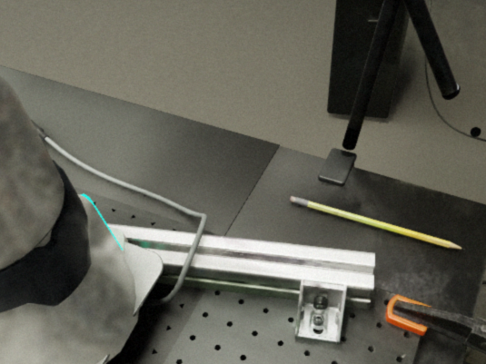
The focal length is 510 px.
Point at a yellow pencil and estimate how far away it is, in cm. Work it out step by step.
Location: (432, 241)
Edge pixels: (289, 198), (465, 249)
Apparent span = sqrt((465 - 289)^2 + (249 - 198)^2) = 183 px
True span ≈ 19.0 cm
Depth = focal length * true span / apparent span = 510 * 19.0 / 183 = 53.0 cm
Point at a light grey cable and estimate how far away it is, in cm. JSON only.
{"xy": [201, 228], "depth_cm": 47.0}
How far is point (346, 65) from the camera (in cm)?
161.3
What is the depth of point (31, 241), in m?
0.30
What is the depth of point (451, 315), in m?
0.43
